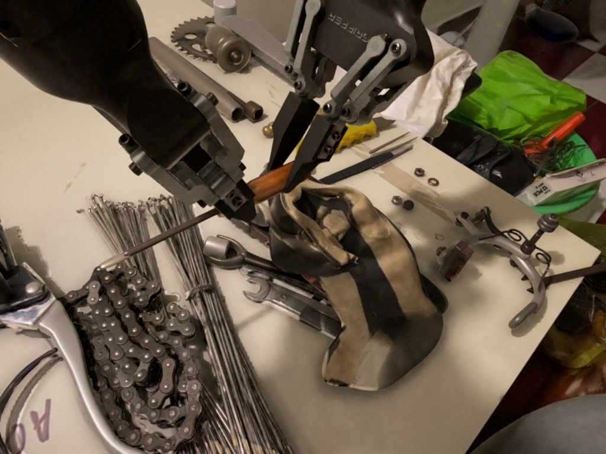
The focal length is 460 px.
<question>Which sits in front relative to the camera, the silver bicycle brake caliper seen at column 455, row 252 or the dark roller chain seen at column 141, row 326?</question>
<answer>the dark roller chain</answer>
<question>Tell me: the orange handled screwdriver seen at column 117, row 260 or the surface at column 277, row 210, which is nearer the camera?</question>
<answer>the orange handled screwdriver seen at column 117, row 260</answer>
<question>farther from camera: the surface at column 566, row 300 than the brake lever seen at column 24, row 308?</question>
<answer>yes</answer>
